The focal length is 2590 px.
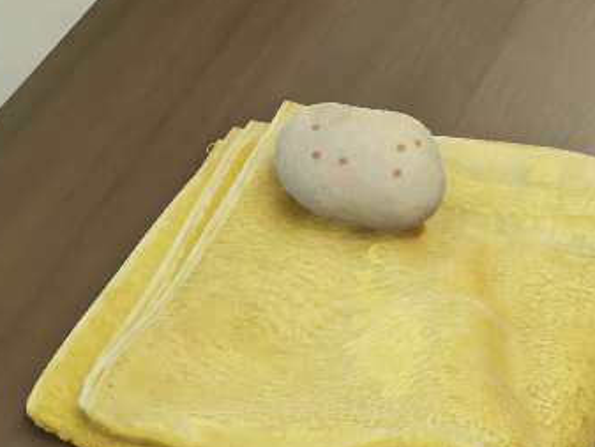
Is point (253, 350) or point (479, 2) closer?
point (253, 350)

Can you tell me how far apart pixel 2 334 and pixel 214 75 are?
0.159 meters

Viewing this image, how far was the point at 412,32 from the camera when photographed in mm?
1008

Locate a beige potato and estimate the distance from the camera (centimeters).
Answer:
(315,143), 87.7 centimeters

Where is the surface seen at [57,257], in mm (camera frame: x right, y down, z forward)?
(-85, 12, 914)

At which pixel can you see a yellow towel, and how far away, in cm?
(285, 301), 86.8 cm

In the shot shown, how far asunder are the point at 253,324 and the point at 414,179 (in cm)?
7.2

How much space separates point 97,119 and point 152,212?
0.198 ft

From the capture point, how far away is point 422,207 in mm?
870

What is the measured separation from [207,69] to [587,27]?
14.9cm

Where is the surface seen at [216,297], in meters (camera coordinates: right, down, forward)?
(-0.027, 0.025, 0.872)

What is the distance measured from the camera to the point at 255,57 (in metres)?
0.999

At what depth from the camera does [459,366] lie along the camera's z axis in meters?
0.808

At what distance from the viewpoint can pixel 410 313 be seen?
2.758ft

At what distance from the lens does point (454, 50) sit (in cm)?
99.8

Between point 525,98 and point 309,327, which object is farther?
point 525,98

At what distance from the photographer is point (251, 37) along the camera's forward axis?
3.311 ft

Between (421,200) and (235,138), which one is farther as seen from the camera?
(235,138)

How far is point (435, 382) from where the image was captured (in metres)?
0.802
